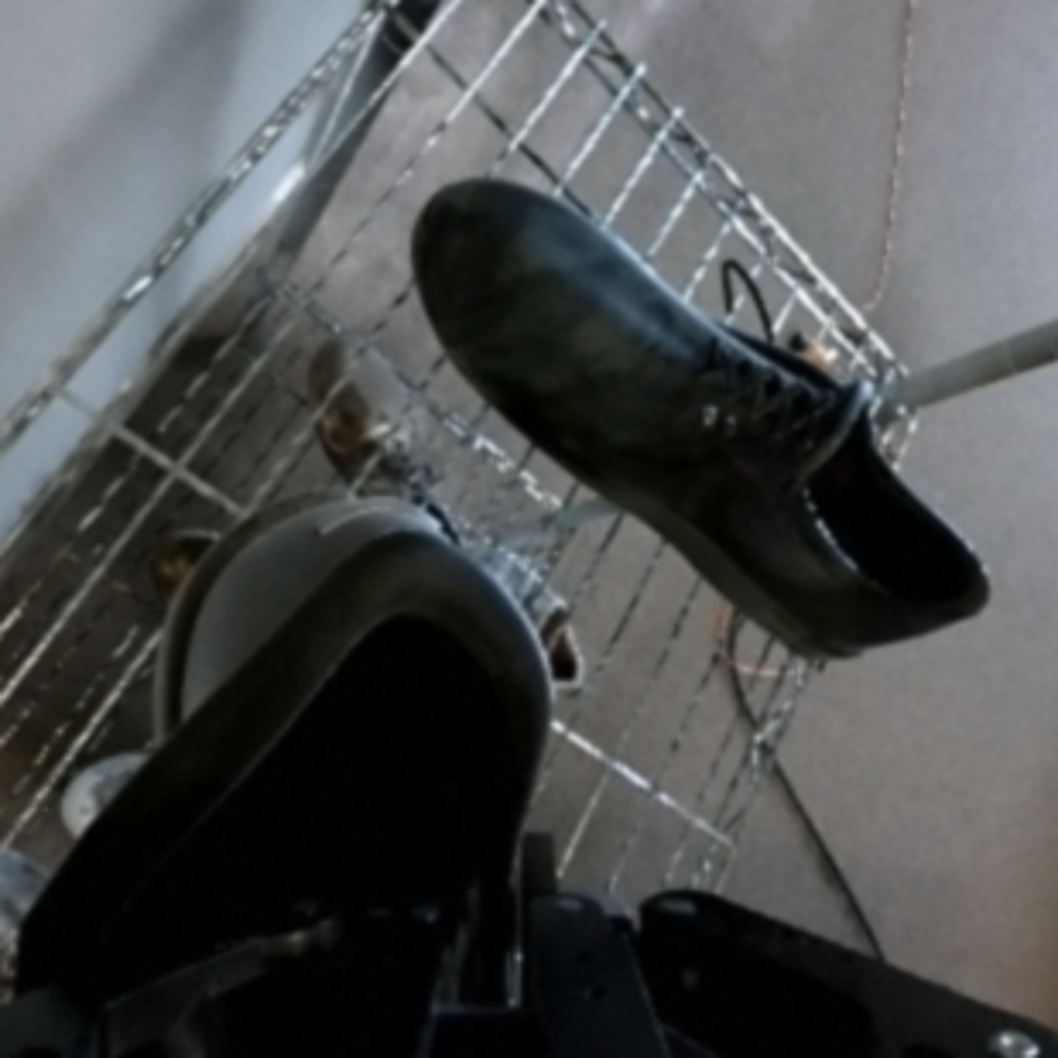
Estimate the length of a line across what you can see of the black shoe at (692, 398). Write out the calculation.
Actual size ≈ 30.9 cm
Edge pixels: (435, 192), (966, 619)
Size in the image = √((966 - 435)² + (619 - 192)²) = 681 px
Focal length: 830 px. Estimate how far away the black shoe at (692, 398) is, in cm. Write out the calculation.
Distance from the camera = focal length · actual size / size in the image = 830 · 30.9 / 681 = 37.7 cm
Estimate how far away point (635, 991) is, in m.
0.095
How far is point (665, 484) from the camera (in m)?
0.390
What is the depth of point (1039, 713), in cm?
160.2
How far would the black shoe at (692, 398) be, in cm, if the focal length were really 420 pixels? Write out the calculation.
Distance from the camera = focal length · actual size / size in the image = 420 · 30.9 / 681 = 19.1 cm
